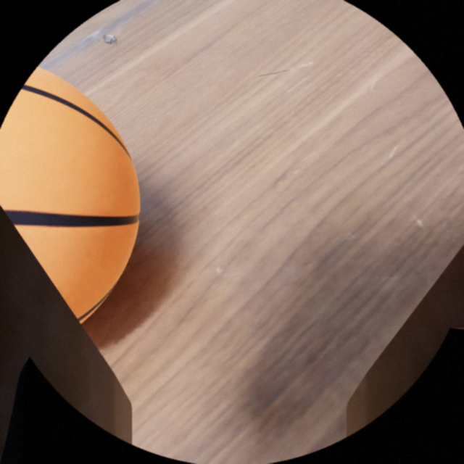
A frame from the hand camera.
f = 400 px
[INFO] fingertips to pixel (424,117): 19 cm
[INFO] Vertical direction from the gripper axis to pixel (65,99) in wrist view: up
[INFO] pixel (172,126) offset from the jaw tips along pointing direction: 17 cm
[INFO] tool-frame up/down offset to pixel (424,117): 11 cm up
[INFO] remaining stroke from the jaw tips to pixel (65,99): 4 cm
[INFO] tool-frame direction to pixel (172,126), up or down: up
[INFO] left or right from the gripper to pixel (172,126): left
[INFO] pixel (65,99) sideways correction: 6 cm to the left
